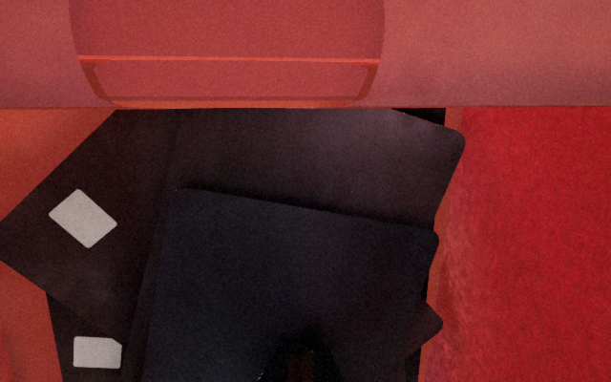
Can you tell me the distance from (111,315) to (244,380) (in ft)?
0.103

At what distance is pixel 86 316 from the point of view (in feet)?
0.294

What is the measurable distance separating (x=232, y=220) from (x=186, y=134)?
1.8 cm

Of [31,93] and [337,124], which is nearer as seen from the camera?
[31,93]

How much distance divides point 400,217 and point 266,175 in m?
0.029

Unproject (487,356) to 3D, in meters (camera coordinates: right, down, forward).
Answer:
(0.037, 0.034, 0.090)

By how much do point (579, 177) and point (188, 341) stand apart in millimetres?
76

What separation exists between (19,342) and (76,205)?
43 mm

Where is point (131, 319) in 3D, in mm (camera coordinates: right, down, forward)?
(-36, 27, 91)

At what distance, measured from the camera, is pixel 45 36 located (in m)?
0.015

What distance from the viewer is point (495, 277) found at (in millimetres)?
86

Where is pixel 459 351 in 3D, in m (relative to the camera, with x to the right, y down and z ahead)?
(0.036, 0.037, 0.102)

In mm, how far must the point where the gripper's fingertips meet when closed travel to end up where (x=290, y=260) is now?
26

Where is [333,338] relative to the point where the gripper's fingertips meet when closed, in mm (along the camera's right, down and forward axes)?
(7, -6, 1)

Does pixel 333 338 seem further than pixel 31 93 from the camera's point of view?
Yes

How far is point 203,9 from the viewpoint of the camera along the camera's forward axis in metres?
0.018

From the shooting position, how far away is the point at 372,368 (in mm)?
99

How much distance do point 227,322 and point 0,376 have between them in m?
0.054

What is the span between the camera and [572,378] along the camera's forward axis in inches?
2.63

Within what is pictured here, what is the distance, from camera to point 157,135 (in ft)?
0.260

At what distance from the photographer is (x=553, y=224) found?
70 mm

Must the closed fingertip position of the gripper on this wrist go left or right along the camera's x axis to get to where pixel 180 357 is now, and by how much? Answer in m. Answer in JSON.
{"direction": "left", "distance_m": 0.025}

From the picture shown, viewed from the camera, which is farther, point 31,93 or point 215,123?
point 215,123

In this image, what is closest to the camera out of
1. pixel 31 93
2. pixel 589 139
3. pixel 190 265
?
pixel 31 93

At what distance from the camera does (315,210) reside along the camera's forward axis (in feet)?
0.276

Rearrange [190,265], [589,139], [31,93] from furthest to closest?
[190,265] → [589,139] → [31,93]
